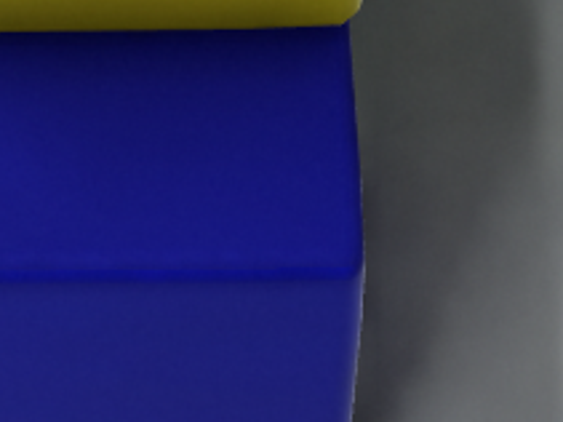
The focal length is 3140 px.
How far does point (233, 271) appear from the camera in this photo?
0.28m

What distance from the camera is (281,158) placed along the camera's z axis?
290mm

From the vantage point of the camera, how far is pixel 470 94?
0.36m

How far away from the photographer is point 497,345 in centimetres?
33.8

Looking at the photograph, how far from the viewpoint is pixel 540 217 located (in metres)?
0.35

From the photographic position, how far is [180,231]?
0.935ft

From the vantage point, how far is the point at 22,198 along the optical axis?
0.29 m

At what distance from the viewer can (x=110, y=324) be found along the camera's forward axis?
0.951 ft

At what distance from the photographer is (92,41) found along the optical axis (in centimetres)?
29.6
